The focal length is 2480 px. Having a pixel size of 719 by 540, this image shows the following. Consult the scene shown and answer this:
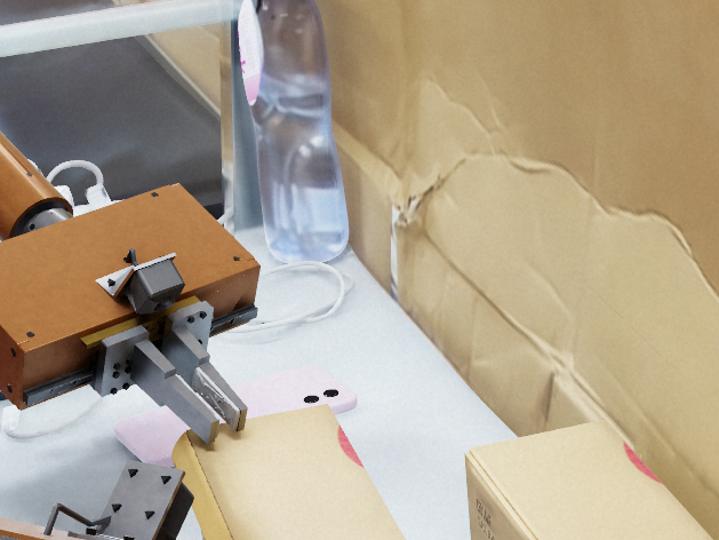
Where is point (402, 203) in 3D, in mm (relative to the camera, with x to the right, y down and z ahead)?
(29, -45, 1663)

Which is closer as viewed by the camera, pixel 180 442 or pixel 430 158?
pixel 180 442

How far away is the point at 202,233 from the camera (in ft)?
4.618

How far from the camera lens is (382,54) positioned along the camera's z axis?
5.475ft

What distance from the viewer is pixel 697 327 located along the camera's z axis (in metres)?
1.258

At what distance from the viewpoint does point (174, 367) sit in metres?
1.332

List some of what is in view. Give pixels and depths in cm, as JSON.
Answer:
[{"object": "clear water bottle", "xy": [286, 62], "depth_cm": 170.3}]

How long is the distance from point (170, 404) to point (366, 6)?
16.93 inches

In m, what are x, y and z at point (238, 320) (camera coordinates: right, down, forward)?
(-0.068, 0.029, 1.407)

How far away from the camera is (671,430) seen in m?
1.298

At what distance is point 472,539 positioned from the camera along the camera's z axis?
132.4 centimetres

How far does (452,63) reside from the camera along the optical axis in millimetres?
1579

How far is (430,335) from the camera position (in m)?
1.637

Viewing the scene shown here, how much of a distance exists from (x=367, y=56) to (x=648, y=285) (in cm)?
42.9

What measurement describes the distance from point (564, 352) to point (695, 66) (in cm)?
26.2

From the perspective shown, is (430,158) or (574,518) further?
(430,158)

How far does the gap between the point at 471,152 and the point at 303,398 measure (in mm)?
187

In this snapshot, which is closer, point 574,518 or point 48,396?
point 574,518
